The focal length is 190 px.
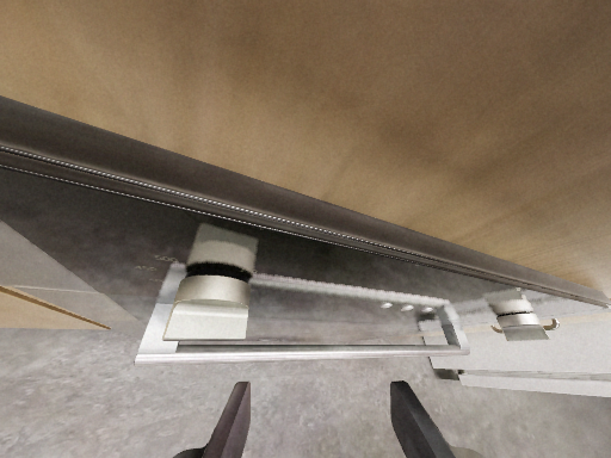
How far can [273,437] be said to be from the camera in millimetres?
586

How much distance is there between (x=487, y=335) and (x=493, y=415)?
1.924 ft

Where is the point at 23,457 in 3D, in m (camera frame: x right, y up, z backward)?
(-0.587, -0.476, -0.401)

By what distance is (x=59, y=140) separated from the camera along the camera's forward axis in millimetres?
55

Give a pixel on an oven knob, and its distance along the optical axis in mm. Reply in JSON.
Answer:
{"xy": [512, 329], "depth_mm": 243}

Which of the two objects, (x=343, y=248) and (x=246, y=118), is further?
(x=343, y=248)

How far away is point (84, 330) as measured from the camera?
0.524m

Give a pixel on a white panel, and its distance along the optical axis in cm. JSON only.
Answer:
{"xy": [550, 382], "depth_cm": 64.7}

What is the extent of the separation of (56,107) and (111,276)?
0.084 meters

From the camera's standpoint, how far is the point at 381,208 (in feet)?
0.337

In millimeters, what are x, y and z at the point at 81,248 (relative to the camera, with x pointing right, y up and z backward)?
(-93, -8, -80)

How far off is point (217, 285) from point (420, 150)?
10.8 centimetres

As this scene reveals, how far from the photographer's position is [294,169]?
81 mm

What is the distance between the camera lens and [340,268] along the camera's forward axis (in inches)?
4.14

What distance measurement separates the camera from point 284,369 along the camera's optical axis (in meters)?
0.688

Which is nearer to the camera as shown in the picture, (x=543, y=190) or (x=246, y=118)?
(x=246, y=118)

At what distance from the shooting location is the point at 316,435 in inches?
24.95

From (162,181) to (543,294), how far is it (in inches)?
10.91

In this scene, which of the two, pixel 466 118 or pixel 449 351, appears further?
pixel 449 351
